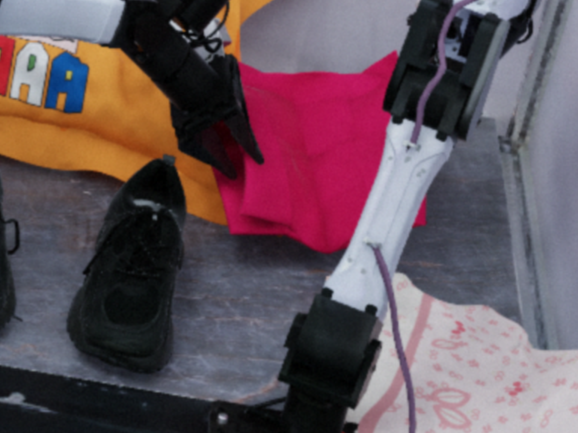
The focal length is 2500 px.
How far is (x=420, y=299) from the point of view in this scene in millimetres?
2720

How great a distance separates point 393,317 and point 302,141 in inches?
17.10

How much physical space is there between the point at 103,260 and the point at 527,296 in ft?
1.817

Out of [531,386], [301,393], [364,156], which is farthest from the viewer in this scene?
[364,156]

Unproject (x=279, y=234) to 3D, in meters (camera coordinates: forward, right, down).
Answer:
(2.719, -0.010, 0.020)

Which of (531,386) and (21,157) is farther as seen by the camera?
(21,157)

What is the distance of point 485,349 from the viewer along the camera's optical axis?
8.736ft

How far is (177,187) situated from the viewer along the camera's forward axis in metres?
2.668

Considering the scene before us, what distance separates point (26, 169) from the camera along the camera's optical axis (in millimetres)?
2821

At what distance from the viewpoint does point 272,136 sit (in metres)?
2.767

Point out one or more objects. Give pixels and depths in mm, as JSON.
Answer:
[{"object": "black shoe", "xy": [141, 291], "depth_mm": 2536}]

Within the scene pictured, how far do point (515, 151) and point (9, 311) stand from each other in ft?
2.839

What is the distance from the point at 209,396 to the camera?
8.305 ft

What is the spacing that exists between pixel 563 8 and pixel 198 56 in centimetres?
60.8

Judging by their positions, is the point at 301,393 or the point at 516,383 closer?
the point at 301,393

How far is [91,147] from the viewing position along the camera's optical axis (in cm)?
282.0

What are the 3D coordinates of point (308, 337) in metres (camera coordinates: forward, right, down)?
(2.426, 0.019, 0.117)

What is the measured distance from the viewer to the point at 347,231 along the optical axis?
9.021 ft
